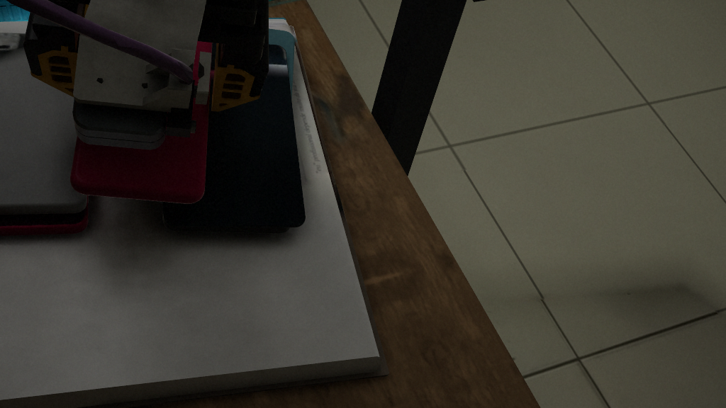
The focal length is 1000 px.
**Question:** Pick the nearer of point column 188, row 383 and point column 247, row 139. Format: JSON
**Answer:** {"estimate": "point column 188, row 383"}

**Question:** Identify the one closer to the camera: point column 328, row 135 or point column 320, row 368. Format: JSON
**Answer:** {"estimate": "point column 320, row 368"}

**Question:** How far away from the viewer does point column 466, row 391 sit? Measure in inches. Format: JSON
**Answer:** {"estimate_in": 22.4}

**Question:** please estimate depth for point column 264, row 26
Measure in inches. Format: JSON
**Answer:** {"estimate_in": 20.2}

